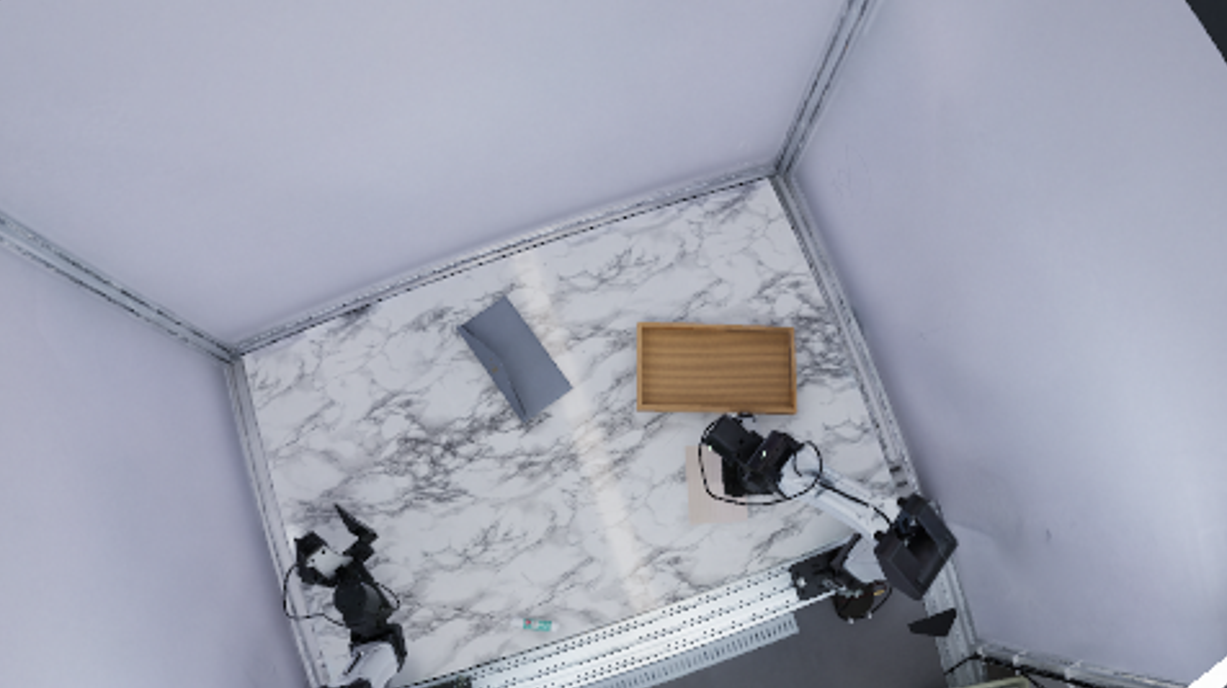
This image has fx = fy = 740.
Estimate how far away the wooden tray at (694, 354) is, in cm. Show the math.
True span: about 27.2 cm
Edges: (641, 368), (788, 368)
Span in the image = 788 - 641 = 147 px
Distance from the camera = focal length * true span / span in the image = 740 * 27.2 / 147 = 136.9 cm
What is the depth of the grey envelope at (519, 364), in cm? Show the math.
True span: about 21.9 cm
Edges: (482, 311), (548, 406)
Span in the image = sqrt((548 - 482)^2 + (406 - 311)^2) = 116 px
Distance from the camera = focal length * true span / span in the image = 740 * 21.9 / 116 = 139.7 cm
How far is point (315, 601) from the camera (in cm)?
129.2
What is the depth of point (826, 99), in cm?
112.6
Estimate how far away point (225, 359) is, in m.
1.405
